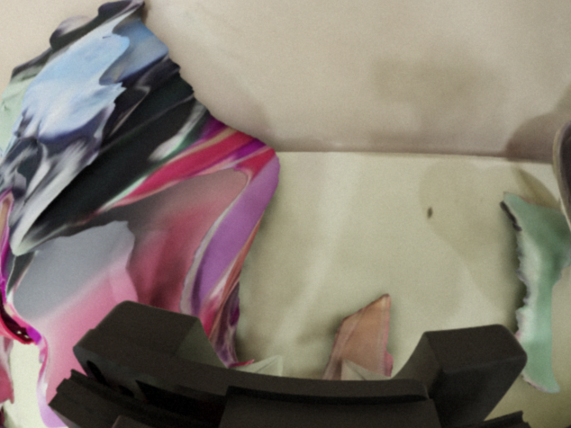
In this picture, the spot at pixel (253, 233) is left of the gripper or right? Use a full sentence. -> Relative to the end effector, the spot at pixel (253, 233) falls on the left.
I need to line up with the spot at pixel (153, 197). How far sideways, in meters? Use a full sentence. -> Compared with the fingertips, the spot at pixel (153, 197) sits off to the side by 0.079 m to the left.
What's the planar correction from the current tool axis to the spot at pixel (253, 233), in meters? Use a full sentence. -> In the gripper's frame, pointing the fingers straight at the spot at pixel (253, 233) calls for a shift of 0.042 m to the left and 0.052 m up.
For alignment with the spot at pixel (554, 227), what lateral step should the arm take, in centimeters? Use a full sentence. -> The off-center distance of the spot at pixel (554, 227) from the gripper centerline is 18.5 cm to the right.
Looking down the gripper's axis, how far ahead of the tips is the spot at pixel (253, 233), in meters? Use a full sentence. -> The forward offset of the spot at pixel (253, 233) from the gripper's fingertips along the approach axis is 0.062 m.
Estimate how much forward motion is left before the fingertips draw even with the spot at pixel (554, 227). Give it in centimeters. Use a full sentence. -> The forward distance from the fingertips along the tool axis to the spot at pixel (554, 227) is 5.2 cm.
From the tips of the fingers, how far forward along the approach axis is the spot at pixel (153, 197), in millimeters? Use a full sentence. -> The along-axis distance from the fingertips to the spot at pixel (153, 197) works out to 10 mm.
